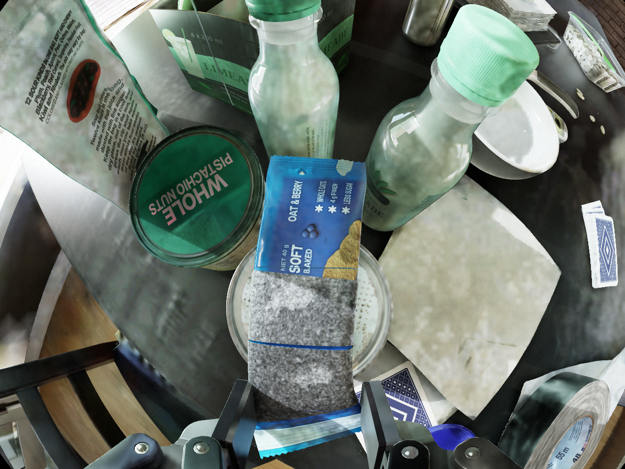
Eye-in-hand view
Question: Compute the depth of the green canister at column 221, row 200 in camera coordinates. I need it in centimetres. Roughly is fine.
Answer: 14

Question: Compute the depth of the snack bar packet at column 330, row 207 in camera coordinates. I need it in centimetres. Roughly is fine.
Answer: 11

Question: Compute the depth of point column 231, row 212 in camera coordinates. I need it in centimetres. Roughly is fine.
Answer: 14

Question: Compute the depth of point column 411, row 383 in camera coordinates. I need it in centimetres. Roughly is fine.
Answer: 17

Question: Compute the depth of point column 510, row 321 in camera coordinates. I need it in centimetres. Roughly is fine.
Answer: 17

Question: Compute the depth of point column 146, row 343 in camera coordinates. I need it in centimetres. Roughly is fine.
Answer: 18

